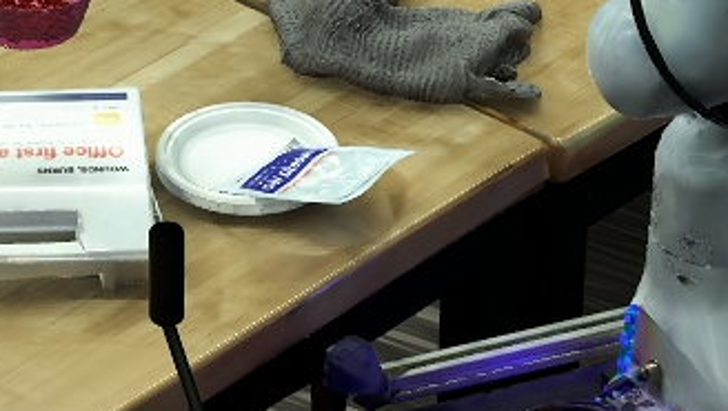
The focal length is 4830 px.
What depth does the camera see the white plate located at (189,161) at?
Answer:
4.04 m
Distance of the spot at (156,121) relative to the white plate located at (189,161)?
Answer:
0.09 m
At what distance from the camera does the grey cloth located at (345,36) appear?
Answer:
4.18 m
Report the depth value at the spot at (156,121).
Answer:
4.11 m
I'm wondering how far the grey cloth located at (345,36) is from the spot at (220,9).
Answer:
0.14 m
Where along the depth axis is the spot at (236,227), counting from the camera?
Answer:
3.97 m
